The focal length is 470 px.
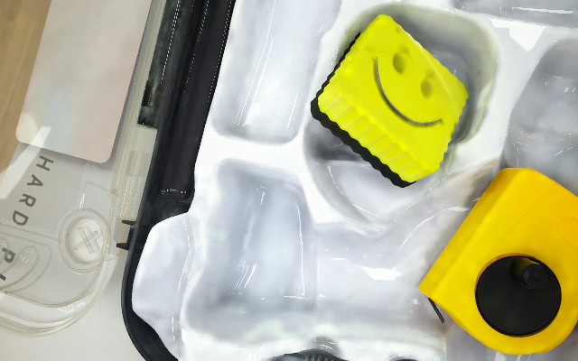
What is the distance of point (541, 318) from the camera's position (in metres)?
0.17

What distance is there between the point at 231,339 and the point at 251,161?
72 mm

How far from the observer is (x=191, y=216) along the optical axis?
0.20 metres

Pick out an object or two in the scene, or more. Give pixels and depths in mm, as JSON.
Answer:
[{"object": "yellow block", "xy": [392, 114], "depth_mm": 173}]

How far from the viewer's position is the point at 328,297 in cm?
20.5

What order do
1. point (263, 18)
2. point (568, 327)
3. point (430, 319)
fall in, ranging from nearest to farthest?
point (568, 327) < point (430, 319) < point (263, 18)

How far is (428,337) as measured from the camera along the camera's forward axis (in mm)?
181

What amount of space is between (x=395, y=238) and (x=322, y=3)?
0.11 meters

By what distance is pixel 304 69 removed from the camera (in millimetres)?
215

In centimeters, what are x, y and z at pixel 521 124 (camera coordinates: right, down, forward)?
(9.7, -2.3, 19.7)

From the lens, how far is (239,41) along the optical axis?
0.675 ft

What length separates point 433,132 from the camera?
7.10 inches

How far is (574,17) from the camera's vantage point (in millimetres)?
183

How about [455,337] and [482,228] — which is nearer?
[482,228]

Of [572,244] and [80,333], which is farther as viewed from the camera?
[80,333]

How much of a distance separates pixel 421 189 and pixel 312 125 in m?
0.05

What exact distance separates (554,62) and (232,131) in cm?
13.6

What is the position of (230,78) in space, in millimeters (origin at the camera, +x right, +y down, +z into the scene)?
(-25, -44, 205)
